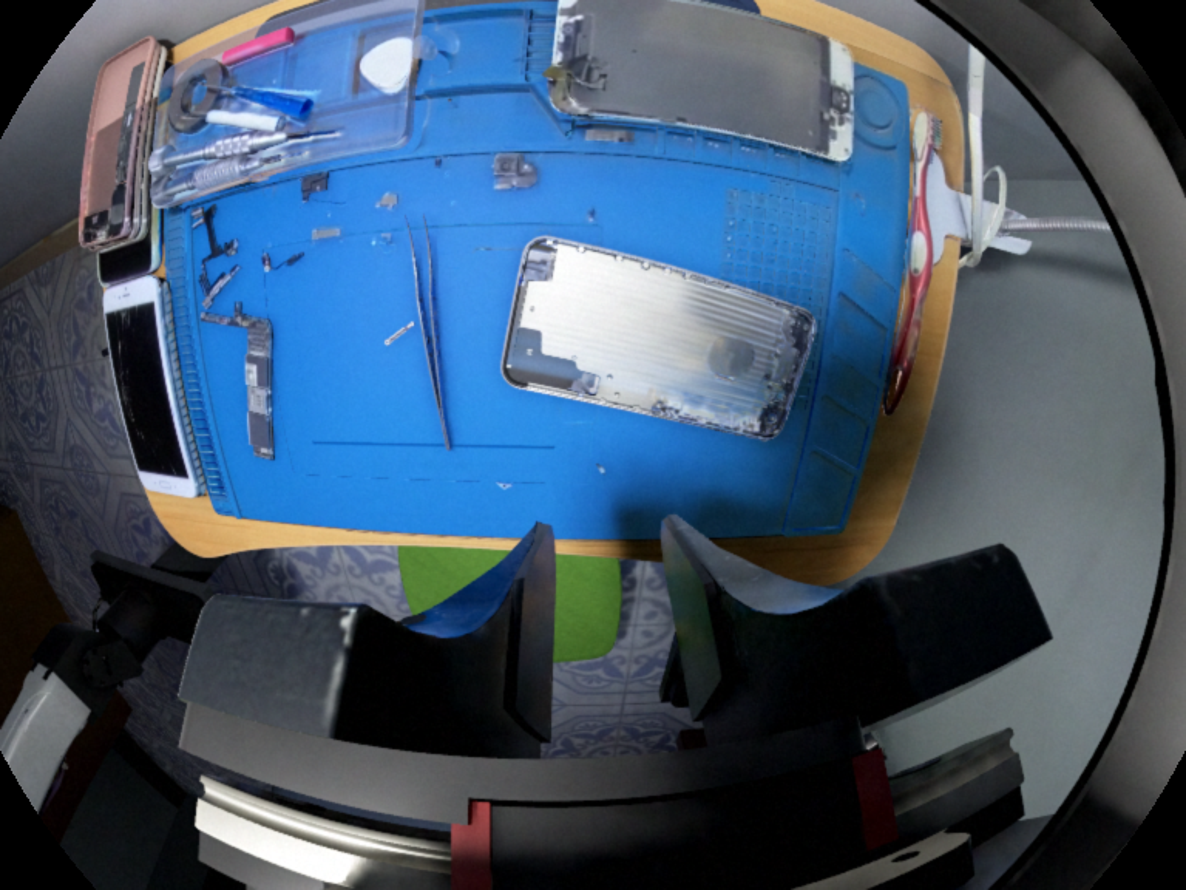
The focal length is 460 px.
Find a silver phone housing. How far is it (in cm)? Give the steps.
Location: (704, 326)
Edge pixels: (643, 413), (674, 266)
Apparent span = sqrt((674 - 643)^2 + (413 - 266)^2) = 150 px
Actual span: about 7.8 cm
Distance = focal length * actual span / apparent span = 460 * 7.8 / 150 = 23.9 cm
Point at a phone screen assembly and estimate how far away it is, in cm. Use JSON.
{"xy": [632, 57], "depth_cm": 15.8}
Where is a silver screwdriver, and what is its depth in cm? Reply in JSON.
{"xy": [223, 167], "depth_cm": 15.2}
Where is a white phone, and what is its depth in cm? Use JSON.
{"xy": [145, 363], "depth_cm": 19.6}
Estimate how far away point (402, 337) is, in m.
0.221
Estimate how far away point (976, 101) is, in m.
0.091
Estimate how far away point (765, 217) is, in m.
0.204
